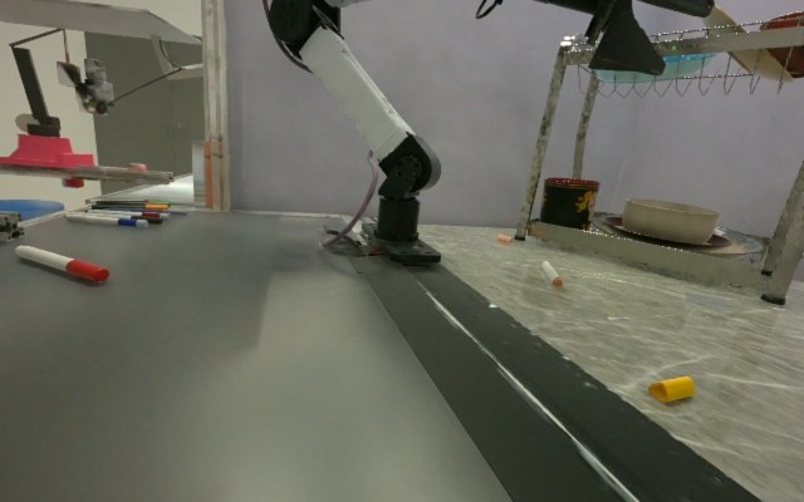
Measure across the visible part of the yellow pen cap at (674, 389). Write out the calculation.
True size: about 3.1 cm
Endpoints: (650, 394), (694, 385)
Size in the image = sqrt((694 - 650)^2 + (394 - 385)^2) = 45 px
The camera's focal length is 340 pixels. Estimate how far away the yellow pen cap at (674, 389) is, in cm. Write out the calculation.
Distance = focal length * true size / size in the image = 340 * 3.1 / 45 = 23.4 cm
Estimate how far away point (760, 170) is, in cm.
73.5
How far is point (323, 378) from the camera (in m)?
0.208
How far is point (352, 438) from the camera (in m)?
0.165
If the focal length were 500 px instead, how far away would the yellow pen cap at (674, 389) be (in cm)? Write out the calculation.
Distance = focal length * true size / size in the image = 500 * 3.1 / 45 = 34.4 cm
